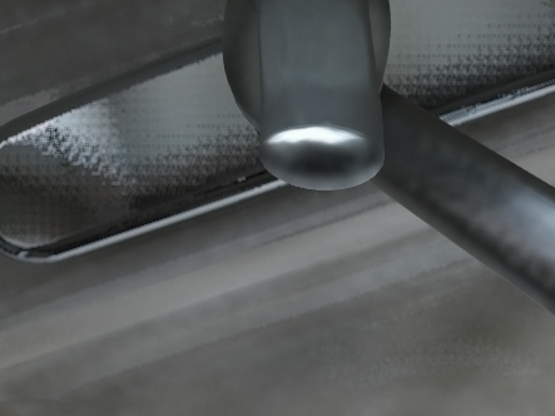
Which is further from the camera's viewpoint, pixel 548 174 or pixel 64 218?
pixel 548 174

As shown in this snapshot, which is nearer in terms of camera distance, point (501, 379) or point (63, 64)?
point (63, 64)

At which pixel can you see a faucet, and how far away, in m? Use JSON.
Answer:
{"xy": [35, 167], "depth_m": 0.321}

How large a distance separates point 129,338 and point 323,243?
153 mm

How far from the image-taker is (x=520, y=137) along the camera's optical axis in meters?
0.327

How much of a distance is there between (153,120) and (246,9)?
0.409ft

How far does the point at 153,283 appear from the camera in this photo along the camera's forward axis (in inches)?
13.58

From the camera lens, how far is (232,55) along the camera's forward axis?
0.220 m

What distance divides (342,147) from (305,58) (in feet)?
0.088

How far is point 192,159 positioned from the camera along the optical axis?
0.317m

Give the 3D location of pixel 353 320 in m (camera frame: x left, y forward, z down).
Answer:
(-0.044, 0.516, 0.065)

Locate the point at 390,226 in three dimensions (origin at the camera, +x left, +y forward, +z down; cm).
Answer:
(-5.4, 42.1, 0.9)

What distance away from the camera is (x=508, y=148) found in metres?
0.329

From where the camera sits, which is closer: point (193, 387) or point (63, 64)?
point (63, 64)

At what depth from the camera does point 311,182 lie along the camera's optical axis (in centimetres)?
12.5

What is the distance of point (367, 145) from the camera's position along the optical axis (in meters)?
0.123

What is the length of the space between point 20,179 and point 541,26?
0.192 m

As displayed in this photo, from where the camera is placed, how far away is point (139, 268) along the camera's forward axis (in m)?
0.333
